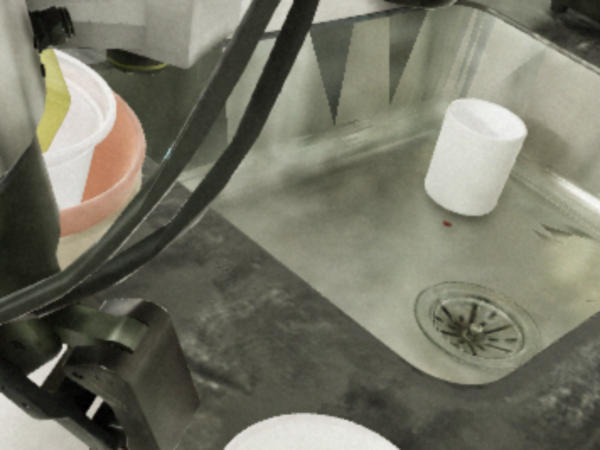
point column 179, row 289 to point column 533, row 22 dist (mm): 638
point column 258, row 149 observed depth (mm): 930
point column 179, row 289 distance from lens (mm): 544
